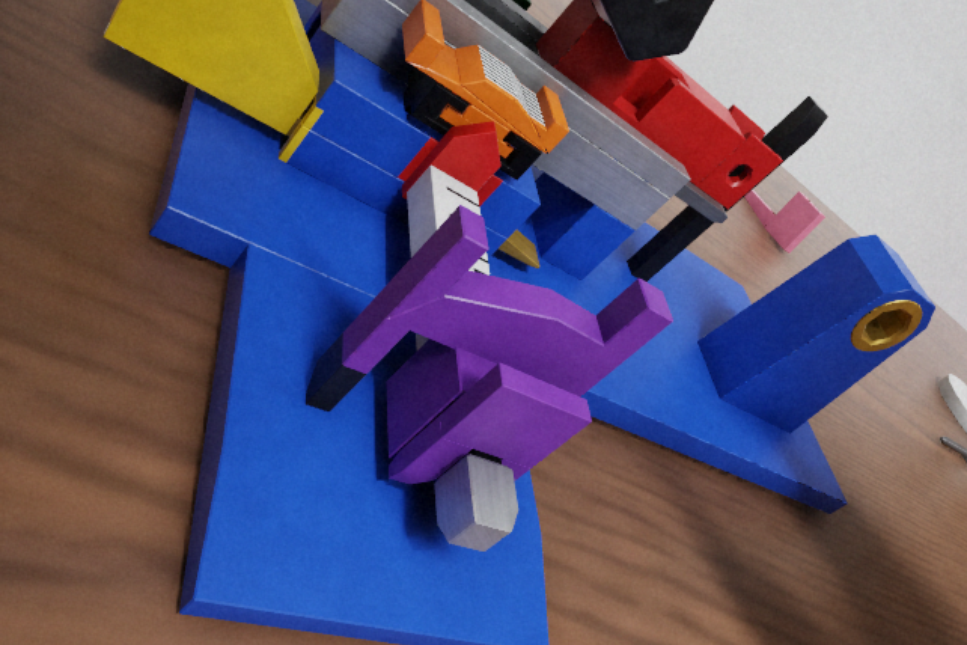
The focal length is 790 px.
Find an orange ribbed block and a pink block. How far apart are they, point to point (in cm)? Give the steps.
Orange ribbed block: pixel (455, 73), depth ≈ 18.1 cm
Pink block: pixel (777, 225), depth ≈ 52.4 cm
Difference in the image plane ≈ 16.1 cm
Depth difference = 52.4 - 18.1 = 34.3 cm
Total distance = √(difference in the image plane² + depth difference²) = √(16.1² + 34.3²) = 37.9 cm
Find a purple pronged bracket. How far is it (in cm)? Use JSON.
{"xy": [536, 409], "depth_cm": 13.0}
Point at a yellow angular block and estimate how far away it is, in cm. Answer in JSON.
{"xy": [259, 64], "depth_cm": 17.0}
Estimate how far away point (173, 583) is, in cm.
11.8
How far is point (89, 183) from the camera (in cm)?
15.4
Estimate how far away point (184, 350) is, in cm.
14.5
